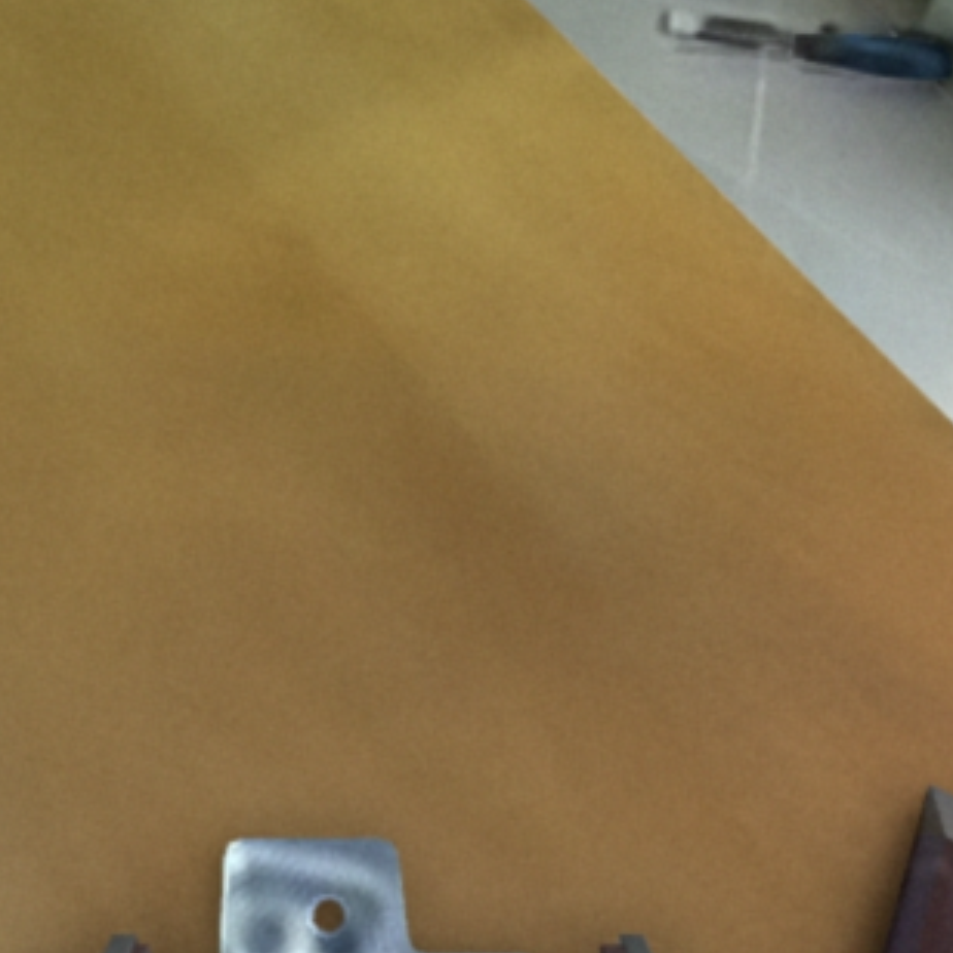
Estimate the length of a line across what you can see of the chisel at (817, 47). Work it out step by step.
Physical size ≈ 23.1 cm
Opposite edges: (675, 29), (952, 64)
Size in the image = √((952 - 675)² + (64 - 29)²) = 279 px
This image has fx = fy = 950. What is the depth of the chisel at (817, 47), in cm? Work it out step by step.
Distance from the camera = focal length × physical size / size in the image = 950 × 23.1 / 279 = 78.7 cm
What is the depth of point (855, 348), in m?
0.186
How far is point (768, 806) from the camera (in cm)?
15.9
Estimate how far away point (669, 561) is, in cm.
17.2
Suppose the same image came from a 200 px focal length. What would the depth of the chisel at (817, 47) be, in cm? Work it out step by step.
Distance from the camera = focal length × physical size / size in the image = 200 × 23.1 / 279 = 16.6 cm
